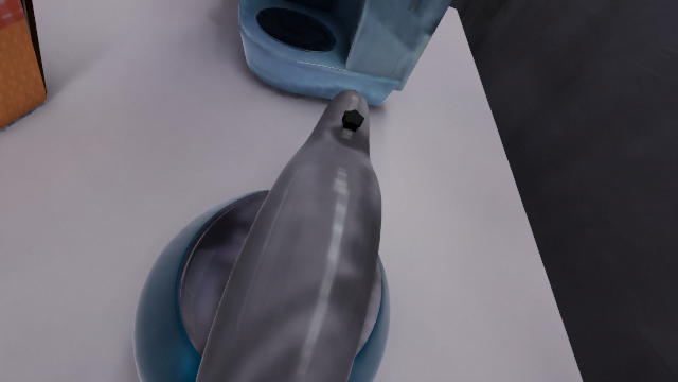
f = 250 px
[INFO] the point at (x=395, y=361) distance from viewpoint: 15.1 centimeters
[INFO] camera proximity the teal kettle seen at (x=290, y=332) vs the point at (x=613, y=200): the teal kettle seen at (x=290, y=332)
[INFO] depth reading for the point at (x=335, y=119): 7.0 centimeters
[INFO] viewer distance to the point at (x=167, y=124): 20.3 centimeters
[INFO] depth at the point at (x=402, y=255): 19.5 centimeters
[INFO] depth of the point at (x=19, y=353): 11.0 centimeters
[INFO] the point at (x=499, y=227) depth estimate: 24.5 centimeters
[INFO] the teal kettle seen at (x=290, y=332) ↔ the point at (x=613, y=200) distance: 83.2 centimeters
